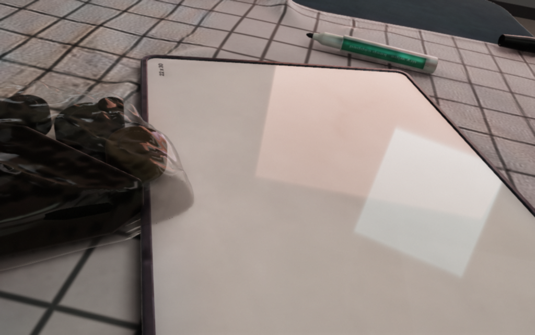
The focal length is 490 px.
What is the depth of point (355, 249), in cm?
23.9
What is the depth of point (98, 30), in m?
0.420
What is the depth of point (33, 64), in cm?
35.4
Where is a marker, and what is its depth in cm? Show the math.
Position in the image: (403, 56)
Edge pixels: (306, 34), (436, 66)
Size in pixels = √((436 − 306)² + (66 − 34)²) = 134 px
Physical size ≈ 12.3 cm
Distance from the camera = focal length × physical size ÷ size in pixels = 490 × 12.3 ÷ 134 = 45.0 cm
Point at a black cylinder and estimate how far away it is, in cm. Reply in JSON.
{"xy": [524, 41], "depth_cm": 54.2}
